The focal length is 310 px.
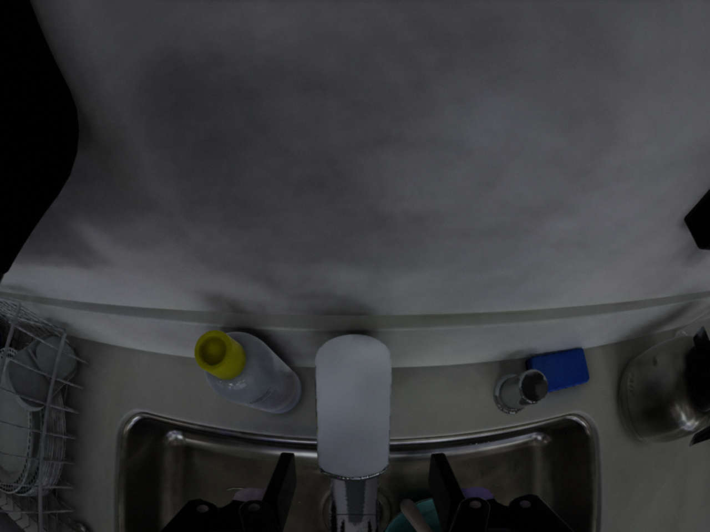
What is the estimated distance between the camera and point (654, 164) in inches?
3.89

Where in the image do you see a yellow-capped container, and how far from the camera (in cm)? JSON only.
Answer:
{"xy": [266, 391], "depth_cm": 24.0}

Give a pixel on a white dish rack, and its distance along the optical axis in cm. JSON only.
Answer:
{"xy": [17, 302], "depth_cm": 22.4}

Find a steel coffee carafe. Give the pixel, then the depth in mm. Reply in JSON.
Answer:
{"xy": [679, 367], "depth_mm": 226}

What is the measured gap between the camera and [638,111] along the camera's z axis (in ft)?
0.256

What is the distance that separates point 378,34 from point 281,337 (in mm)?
254

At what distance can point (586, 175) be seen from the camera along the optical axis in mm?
115

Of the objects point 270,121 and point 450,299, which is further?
point 450,299

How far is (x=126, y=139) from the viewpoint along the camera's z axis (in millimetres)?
99

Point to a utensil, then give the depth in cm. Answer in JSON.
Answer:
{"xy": [416, 516], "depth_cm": 32.9}

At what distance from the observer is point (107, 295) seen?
0.242m

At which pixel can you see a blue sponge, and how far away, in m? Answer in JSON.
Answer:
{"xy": [556, 373], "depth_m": 0.345}

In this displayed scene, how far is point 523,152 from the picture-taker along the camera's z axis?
0.109 metres

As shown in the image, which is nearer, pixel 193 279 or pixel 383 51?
pixel 383 51

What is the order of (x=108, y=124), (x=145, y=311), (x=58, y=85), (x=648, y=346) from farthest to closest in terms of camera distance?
1. (x=648, y=346)
2. (x=145, y=311)
3. (x=108, y=124)
4. (x=58, y=85)

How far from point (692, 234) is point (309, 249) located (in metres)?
0.273

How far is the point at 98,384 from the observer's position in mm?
353

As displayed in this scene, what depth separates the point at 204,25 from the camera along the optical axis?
0.066 meters

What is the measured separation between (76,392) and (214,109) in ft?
1.858

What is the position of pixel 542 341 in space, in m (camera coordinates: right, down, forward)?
(0.222, 0.089, 0.309)

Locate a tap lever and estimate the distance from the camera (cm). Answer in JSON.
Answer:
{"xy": [356, 392], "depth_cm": 18.3}

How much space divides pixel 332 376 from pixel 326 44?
7.36 inches

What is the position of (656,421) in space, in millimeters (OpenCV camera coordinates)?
(419, 216, 235)
